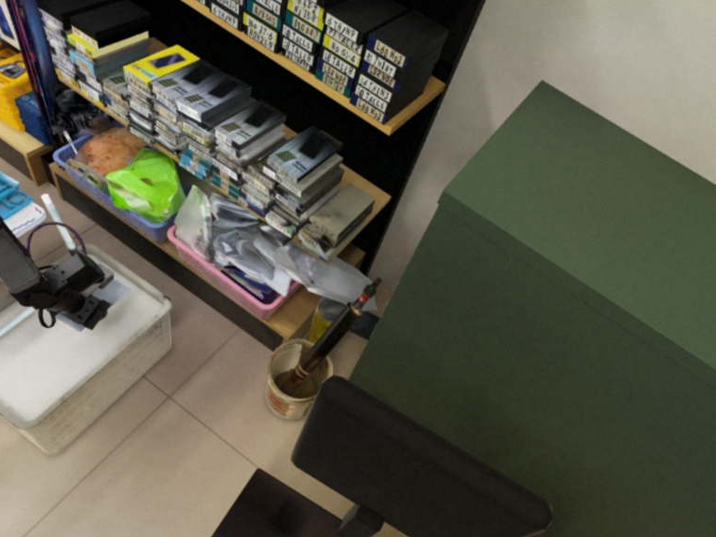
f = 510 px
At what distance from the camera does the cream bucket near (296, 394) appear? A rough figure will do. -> Around 1.5 m.
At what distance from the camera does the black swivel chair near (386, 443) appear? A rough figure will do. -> Around 0.7 m.
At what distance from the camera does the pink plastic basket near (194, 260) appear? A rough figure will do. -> Around 1.5 m.
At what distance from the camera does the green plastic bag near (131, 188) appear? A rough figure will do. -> Around 1.4 m.
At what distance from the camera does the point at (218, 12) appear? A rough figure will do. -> Around 1.1 m.
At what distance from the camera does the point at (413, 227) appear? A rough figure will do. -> Around 1.6 m.
